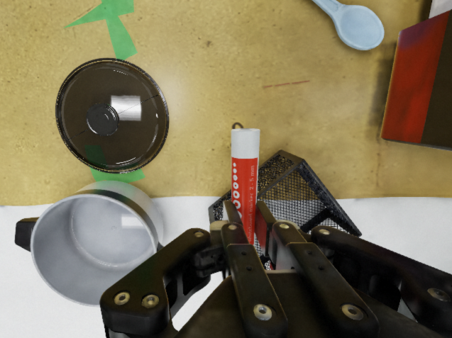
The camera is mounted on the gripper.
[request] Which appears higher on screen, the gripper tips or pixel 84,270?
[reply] the gripper tips
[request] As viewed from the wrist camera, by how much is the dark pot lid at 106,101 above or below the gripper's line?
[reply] up: 7.9 centimetres
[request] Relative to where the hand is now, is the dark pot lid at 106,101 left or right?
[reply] left
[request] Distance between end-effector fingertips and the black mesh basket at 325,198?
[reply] ~12.8 centimetres
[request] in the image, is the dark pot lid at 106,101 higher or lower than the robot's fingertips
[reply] higher
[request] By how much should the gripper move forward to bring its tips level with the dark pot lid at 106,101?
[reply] ~9.1 centimetres
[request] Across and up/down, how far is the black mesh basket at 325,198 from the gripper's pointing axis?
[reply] right: 10.2 centimetres / down: 2.0 centimetres
